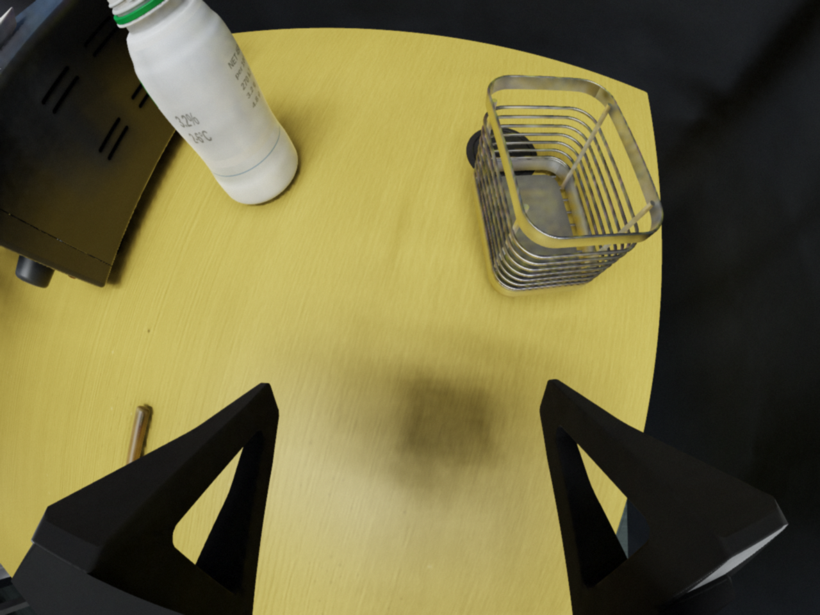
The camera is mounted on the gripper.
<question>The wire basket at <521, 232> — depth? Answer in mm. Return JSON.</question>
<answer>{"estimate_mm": 246}</answer>
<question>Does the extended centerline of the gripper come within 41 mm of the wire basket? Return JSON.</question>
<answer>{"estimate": false}</answer>
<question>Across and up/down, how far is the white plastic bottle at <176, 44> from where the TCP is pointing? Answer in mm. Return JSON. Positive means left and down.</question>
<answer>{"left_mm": 112, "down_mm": -127}</answer>
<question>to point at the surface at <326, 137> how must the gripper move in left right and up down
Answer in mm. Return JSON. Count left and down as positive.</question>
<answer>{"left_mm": 67, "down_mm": -57}</answer>
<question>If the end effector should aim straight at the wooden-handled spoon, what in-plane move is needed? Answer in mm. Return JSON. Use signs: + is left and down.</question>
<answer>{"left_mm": 209, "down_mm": 118}</answer>
